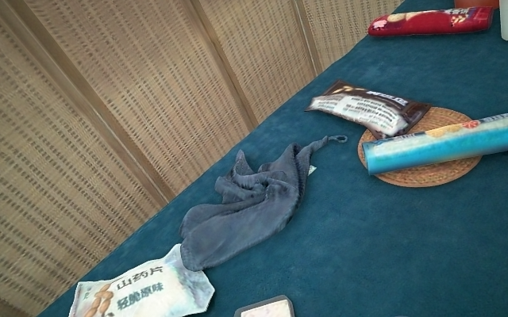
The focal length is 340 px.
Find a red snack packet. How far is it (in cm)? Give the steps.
Location: (419, 21)
Edges: (430, 11), (432, 33)
Size in pixels = √((432 − 430)² + (33 − 11)²) = 22 px
Actual size ≈ 4.2 cm
Depth = focal length × actual size / size in pixels = 340 × 4.2 / 22 = 64.9 cm
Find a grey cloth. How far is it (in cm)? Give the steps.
Location: (224, 234)
Edges: (192, 271), (299, 144)
Size in pixels = √((299 − 192)² + (271 − 144)²) = 166 px
Actual size ≈ 24.4 cm
Depth = focal length × actual size / size in pixels = 340 × 24.4 / 166 = 50.0 cm
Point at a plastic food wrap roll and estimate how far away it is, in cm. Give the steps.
Location: (403, 155)
Edges: (434, 129), (441, 162)
Size in pixels = √((441 − 434)² + (162 − 129)²) = 34 px
Actual size ≈ 4.1 cm
Depth = focal length × actual size / size in pixels = 340 × 4.1 / 34 = 41.0 cm
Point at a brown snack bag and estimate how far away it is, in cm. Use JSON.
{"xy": [398, 117], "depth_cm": 49.8}
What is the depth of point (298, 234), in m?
0.44
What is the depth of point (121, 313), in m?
0.40
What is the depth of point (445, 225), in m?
0.38
